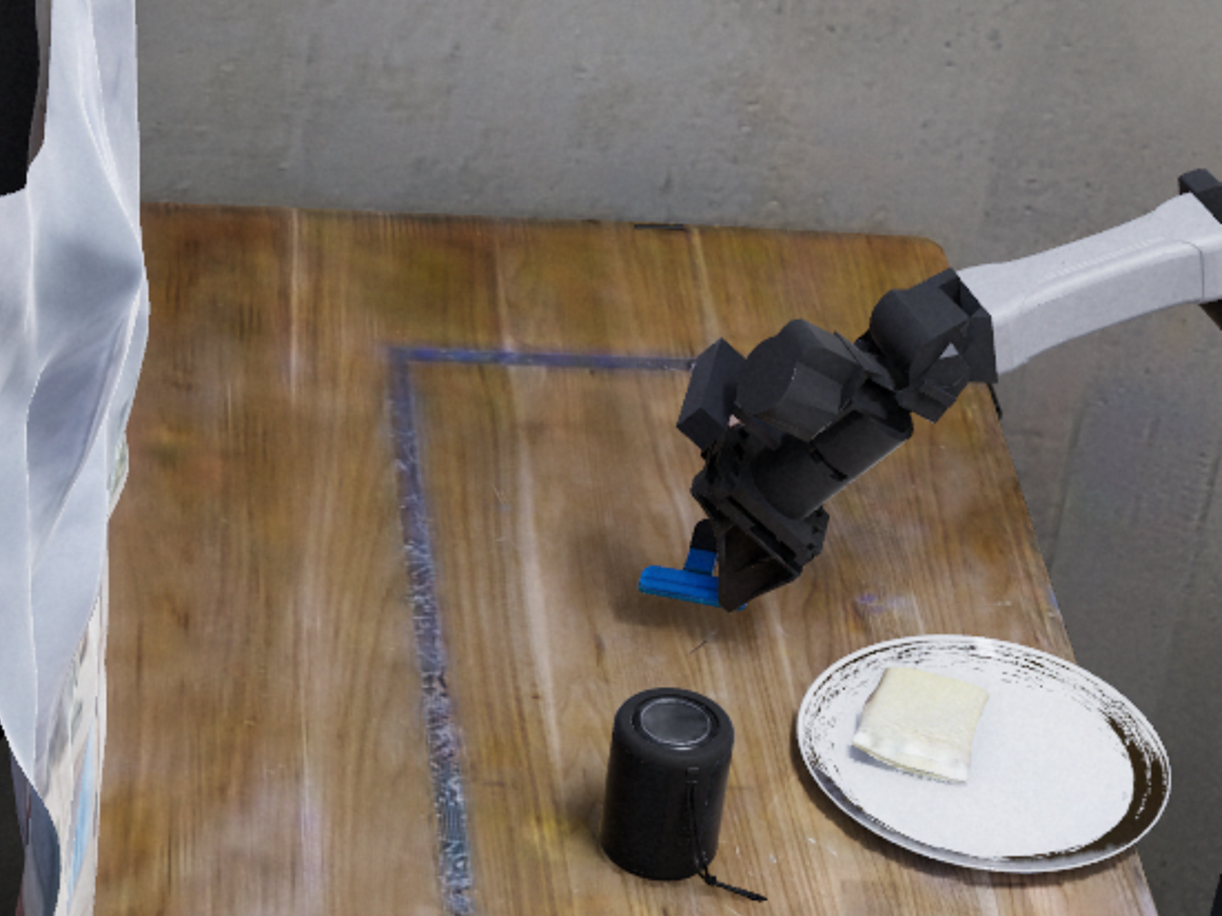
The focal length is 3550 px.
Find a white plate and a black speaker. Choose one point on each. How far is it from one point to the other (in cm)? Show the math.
White plate: pixel (1081, 750), depth ≈ 251.1 cm
Black speaker: pixel (650, 726), depth ≈ 232.6 cm
Difference across the image ≈ 31.3 cm
Depth difference = 251.1 - 232.6 = 18.5 cm
Straight-line distance = sqrt(difference across the image^2 + depth difference^2) = sqrt(31.3^2 + 18.5^2) = 36.4 cm
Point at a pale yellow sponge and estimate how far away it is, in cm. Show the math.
Position in the image: (903, 721)
Edges: (862, 707), (973, 735)
Size in the image = sqrt((973 - 862)^2 + (735 - 707)^2) = 114 px
Physical size ≈ 8.0 cm
Depth = focal length * physical size / size in the image = 3550 * 8.0 / 114 = 249.1 cm
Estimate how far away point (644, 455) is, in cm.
277.9
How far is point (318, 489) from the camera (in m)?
2.702
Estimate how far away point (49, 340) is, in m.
1.428
